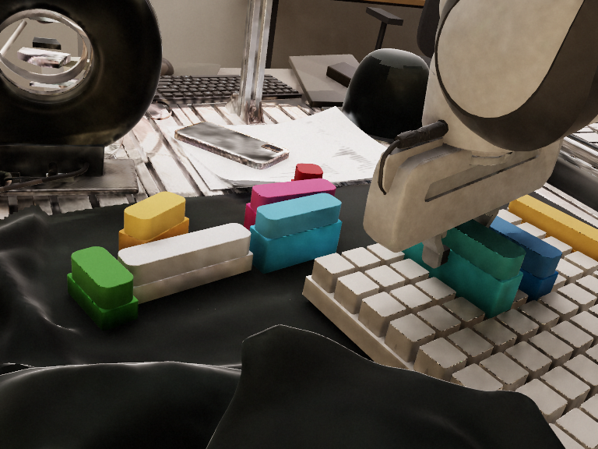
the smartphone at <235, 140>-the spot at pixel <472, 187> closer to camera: spot at pixel <472, 187>
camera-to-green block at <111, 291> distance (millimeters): 453
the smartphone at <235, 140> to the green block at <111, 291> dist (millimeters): 416
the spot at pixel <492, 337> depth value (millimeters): 463
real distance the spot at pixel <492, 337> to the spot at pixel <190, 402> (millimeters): 244
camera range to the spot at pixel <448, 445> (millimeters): 313
